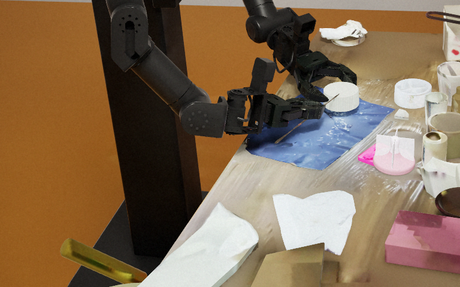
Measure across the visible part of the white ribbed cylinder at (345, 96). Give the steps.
Actual span ≈ 7.9 cm
Opposite edges: (327, 96), (358, 96)
Span in the image = 358 − 327 = 31 px
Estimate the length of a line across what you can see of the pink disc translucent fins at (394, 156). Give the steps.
Actual span ≈ 8.7 cm
Opposite edges: (394, 135), (394, 175)
Span in the image = 175 − 135 = 40 px
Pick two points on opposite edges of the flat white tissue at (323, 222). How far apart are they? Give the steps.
Actual span ≈ 14.7 cm
Opposite edges: (279, 226), (351, 221)
Span in the image = √((351 − 279)² + (226 − 221)²) = 72 px
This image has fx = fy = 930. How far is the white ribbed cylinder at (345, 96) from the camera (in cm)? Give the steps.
Depth = focal length × actual span / span in the image = 930 × 7.9 / 31 = 237.0 cm
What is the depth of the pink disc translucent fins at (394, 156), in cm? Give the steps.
Depth = focal length × actual span / span in the image = 930 × 8.7 / 40 = 202.3 cm
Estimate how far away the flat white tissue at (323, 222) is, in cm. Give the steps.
Depth = focal length × actual span / span in the image = 930 × 14.7 / 72 = 189.9 cm
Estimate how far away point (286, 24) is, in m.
2.435
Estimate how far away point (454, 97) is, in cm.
221.7
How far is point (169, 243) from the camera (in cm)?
260.7
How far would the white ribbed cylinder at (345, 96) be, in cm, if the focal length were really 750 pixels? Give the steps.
Depth = focal length × actual span / span in the image = 750 × 7.9 / 31 = 191.1 cm
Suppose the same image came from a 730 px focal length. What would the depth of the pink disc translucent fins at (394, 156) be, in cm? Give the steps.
Depth = focal length × actual span / span in the image = 730 × 8.7 / 40 = 158.8 cm
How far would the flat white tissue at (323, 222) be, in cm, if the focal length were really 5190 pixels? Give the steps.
Depth = focal length × actual span / span in the image = 5190 × 14.7 / 72 = 1059.6 cm
